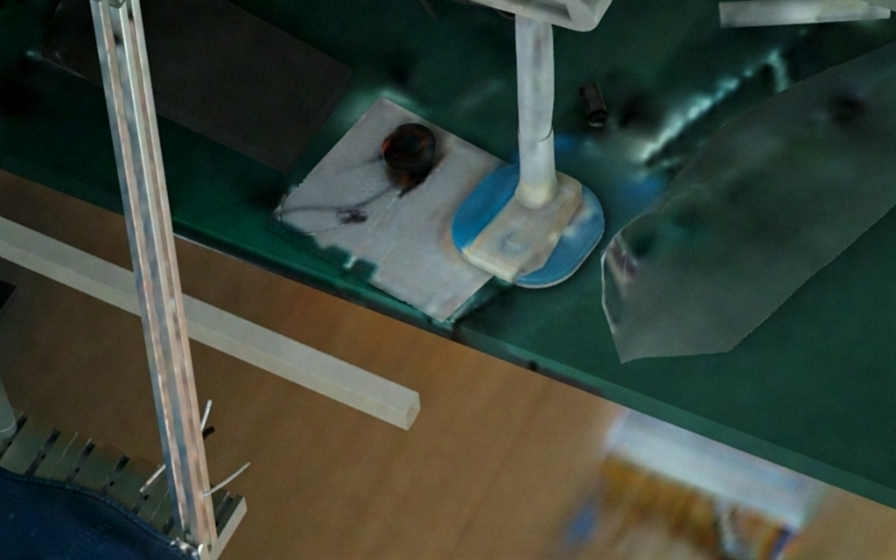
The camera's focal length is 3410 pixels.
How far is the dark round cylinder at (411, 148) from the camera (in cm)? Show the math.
Physical size ≈ 5.8 cm
Edge pixels: (382, 148), (436, 148)
Size in pixels = 436 − 382 = 54 px
Distance from the camera = focal length × physical size / size in pixels = 3410 × 5.8 / 54 = 366.3 cm
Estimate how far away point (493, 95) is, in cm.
372.8
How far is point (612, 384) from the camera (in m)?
3.49
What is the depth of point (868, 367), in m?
3.48
